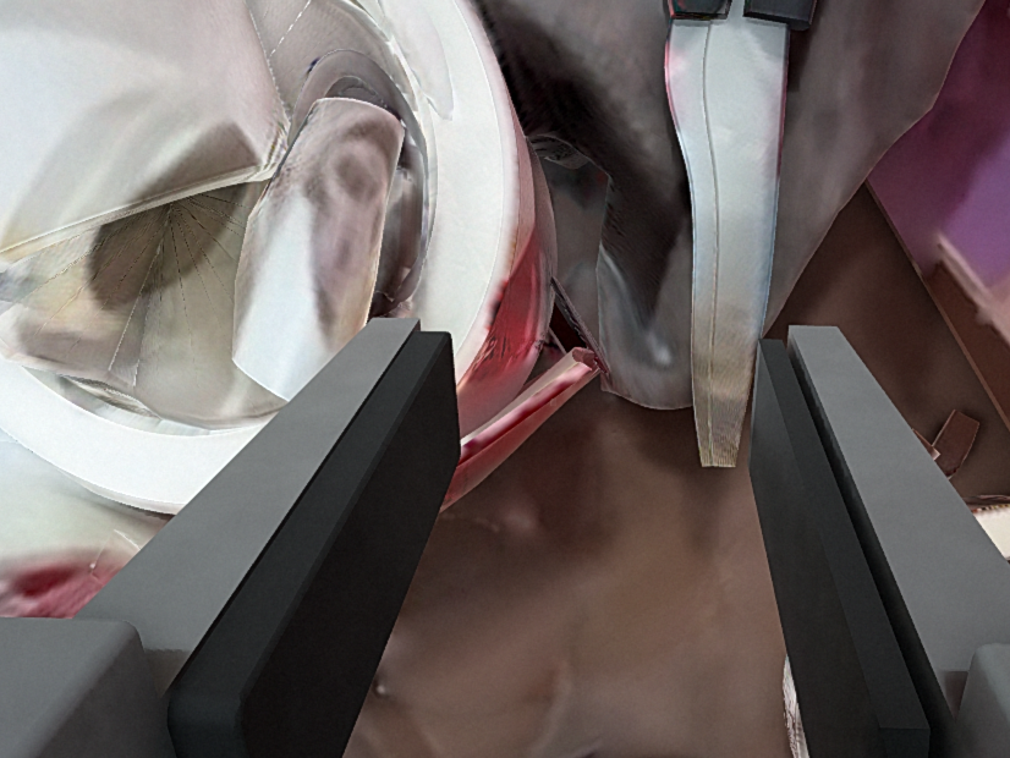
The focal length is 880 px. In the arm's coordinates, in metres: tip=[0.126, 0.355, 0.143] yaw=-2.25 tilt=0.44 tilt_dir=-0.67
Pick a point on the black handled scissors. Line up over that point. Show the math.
Black handled scissors: pixel (703, 77)
Going straight down, the gripper lands at: (629, 405)
Gap right in the image ≈ 0.013 m
Gap up in the image ≈ 0.058 m
Image right, in the arm's axes = (cos(yaw), sin(yaw)) = (cos(-2.25), sin(-2.25)) = (-0.628, -0.778)
Image up, in the arm's axes = (-sin(yaw), cos(yaw)) = (0.778, -0.628)
Move = gap right · image right + gap up · image up = 0.013 · (-0.628, -0.778) + 0.058 · (0.778, -0.628) = (0.037, -0.047) m
Target = tip + move = (0.126, 0.355) + (0.037, -0.047) = (0.163, 0.308) m
Length of the move = √(0.037² + (-0.047)²) = 0.060 m
Lined up before moving (within 0.02 m)? 0.060 ≥ 0.02, so no
